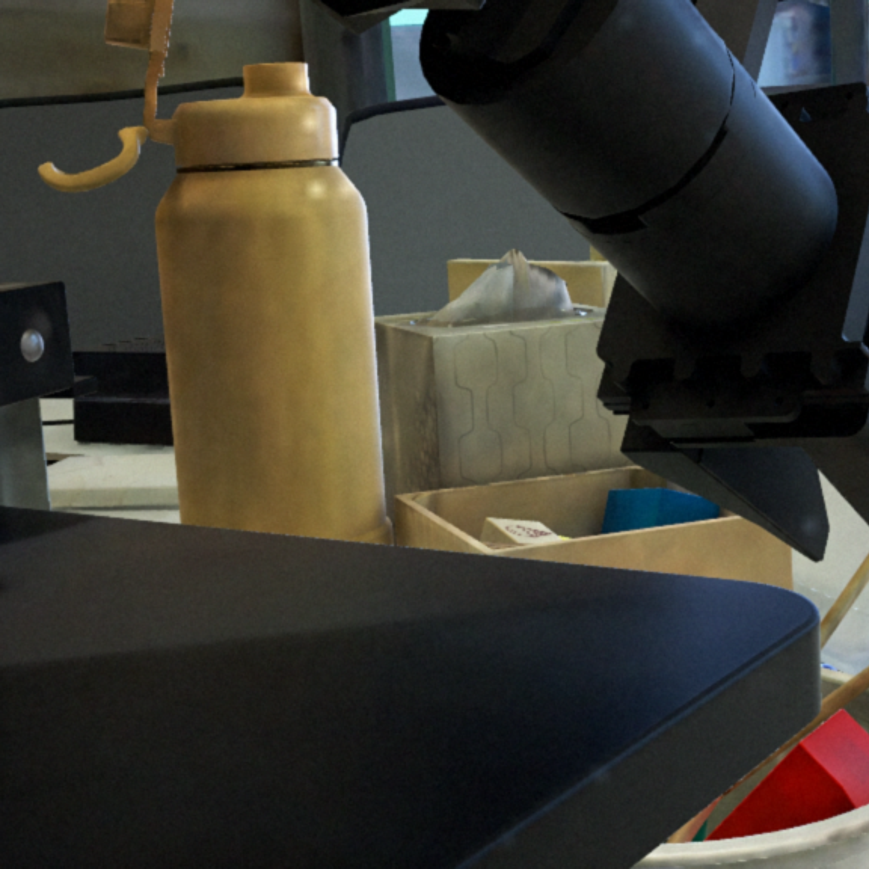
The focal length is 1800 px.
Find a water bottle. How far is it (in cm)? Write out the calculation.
Position in the image: (255, 456)
Edges: (167, 364), (375, 347)
Apparent size = √((375 - 167)² + (364 - 347)²) = 209 px
Real size ≈ 8.8 cm
Depth = focal length × real size / apparent size = 1800 × 8.8 / 209 = 75.8 cm
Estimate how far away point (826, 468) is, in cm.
47.0
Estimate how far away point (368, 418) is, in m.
0.78
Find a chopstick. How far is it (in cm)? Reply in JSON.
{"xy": [838, 614], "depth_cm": 53.5}
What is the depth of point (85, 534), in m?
0.35
